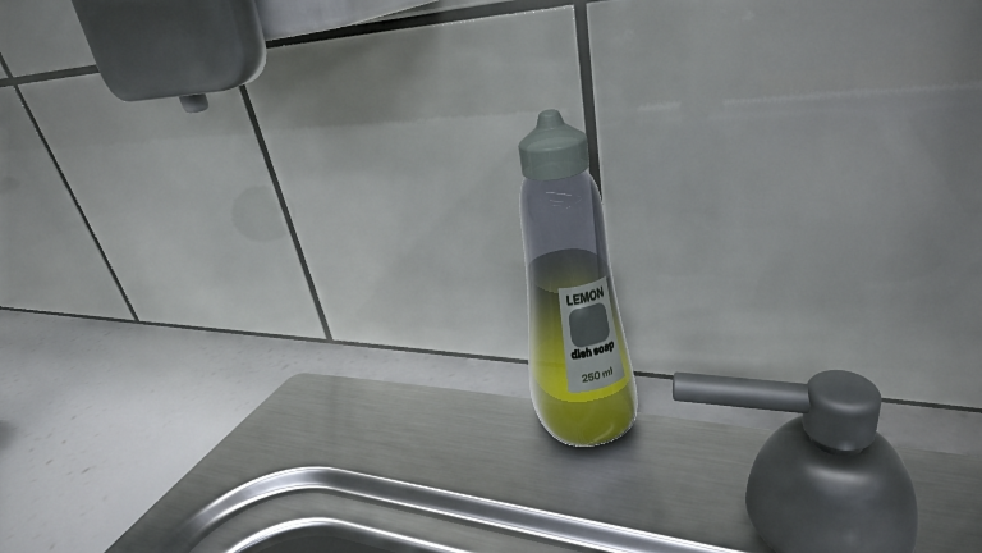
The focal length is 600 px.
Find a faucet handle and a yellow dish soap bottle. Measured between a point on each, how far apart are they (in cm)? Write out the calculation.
Faucet handle: pixel (830, 406), depth ≈ 20.8 cm
Yellow dish soap bottle: pixel (574, 366), depth ≈ 27.3 cm
Offset across the image ≈ 8.0 cm
Depth offset = 27.3 - 20.8 = 6.5 cm
Distance = √(offset across the image² + depth offset²) = √(8.0² + 6.5²) = 10.3 cm
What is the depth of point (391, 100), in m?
0.315
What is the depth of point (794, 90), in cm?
24.4
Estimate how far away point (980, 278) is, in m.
0.253
